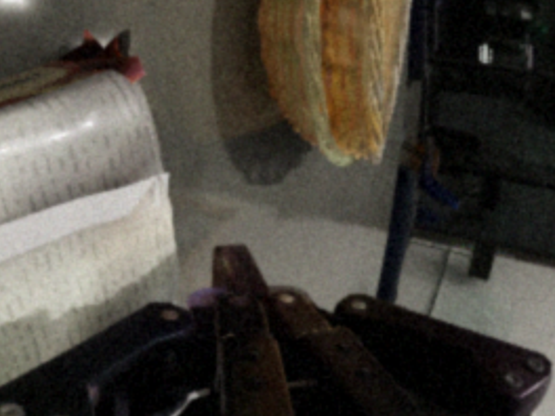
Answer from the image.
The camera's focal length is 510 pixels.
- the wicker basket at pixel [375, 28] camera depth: 238 millimeters
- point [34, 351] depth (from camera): 131 millimeters
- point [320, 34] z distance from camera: 249 millimeters
